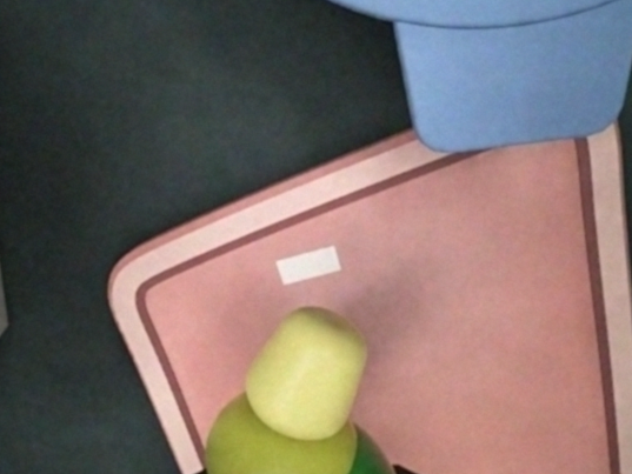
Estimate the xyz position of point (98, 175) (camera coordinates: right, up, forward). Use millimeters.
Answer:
(-63, 18, 134)

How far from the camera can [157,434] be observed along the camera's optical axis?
0.16 meters

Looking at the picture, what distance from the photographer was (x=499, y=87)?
80mm

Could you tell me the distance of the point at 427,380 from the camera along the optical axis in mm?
143

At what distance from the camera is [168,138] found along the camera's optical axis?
0.13 meters

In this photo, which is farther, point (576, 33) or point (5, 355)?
point (5, 355)

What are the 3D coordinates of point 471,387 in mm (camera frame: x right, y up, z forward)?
(47, -46, 144)

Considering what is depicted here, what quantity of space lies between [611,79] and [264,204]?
0.08m

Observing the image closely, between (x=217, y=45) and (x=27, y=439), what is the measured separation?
150mm

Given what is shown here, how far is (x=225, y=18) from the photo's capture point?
0.397ft

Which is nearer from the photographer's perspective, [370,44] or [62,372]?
[370,44]

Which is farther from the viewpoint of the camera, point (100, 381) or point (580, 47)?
point (100, 381)

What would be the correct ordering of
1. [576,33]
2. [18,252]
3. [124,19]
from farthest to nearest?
[18,252] > [124,19] > [576,33]

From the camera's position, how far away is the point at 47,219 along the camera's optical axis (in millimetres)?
138

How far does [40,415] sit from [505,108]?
17.2 centimetres

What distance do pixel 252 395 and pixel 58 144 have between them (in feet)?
0.31

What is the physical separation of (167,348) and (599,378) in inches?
5.10

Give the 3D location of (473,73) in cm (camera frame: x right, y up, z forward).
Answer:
(2.6, 2.7, 8.0)

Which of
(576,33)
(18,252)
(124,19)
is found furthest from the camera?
(18,252)

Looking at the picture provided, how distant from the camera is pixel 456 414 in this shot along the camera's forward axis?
147mm

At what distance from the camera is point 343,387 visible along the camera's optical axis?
84 millimetres

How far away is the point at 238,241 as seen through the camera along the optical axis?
0.13 meters

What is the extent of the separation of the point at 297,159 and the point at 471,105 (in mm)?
60
